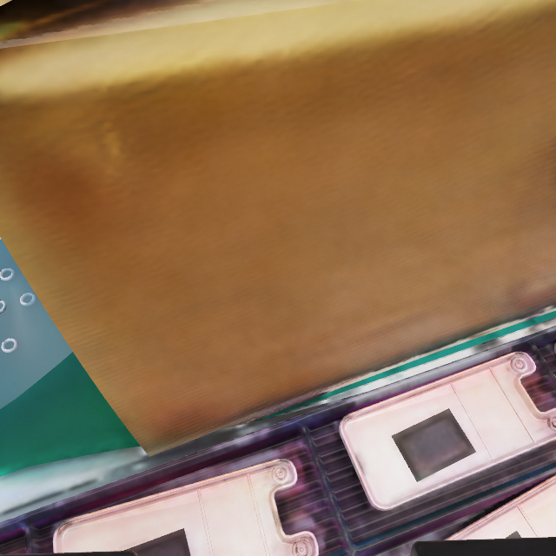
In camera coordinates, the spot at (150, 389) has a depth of 0.20m.
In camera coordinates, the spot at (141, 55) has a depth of 0.10m.
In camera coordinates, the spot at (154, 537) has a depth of 0.23m.
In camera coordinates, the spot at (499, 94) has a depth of 0.14m.
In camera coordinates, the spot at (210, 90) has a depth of 0.11m.
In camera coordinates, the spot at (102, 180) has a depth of 0.12m.
